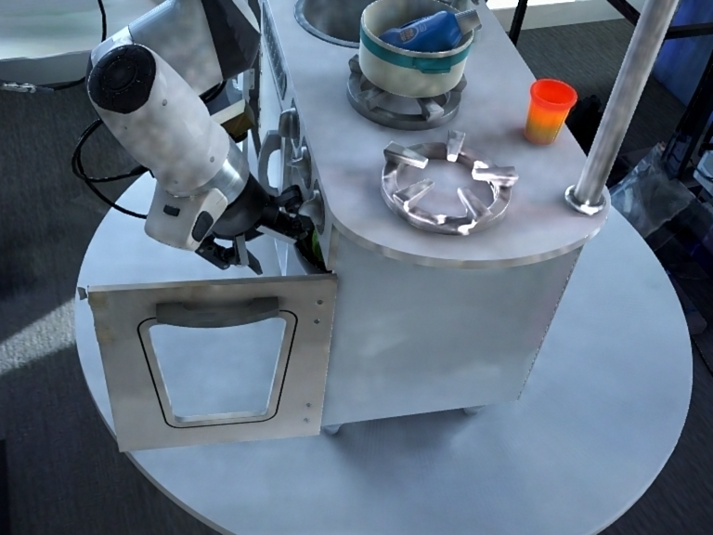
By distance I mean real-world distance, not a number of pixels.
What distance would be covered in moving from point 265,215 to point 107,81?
252 millimetres

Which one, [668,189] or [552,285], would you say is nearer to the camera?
[552,285]

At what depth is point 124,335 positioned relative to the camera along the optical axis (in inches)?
34.31

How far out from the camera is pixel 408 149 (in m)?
0.863

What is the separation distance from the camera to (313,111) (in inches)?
35.93

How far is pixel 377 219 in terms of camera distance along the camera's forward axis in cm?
79.8

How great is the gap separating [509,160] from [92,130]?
43.9 cm

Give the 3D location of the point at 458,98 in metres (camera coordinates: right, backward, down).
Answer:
(0.116, -0.939, -0.192)

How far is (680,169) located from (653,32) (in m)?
1.854

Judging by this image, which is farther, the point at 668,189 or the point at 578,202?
the point at 668,189

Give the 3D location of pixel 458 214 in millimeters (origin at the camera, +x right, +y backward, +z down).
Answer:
(101, -817, -53)

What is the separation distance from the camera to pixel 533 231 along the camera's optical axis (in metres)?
0.810

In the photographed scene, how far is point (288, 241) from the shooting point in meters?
0.972

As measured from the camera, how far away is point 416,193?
79.1cm

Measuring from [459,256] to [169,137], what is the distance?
292 mm

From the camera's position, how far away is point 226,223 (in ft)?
2.914

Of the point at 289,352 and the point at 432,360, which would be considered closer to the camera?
the point at 289,352
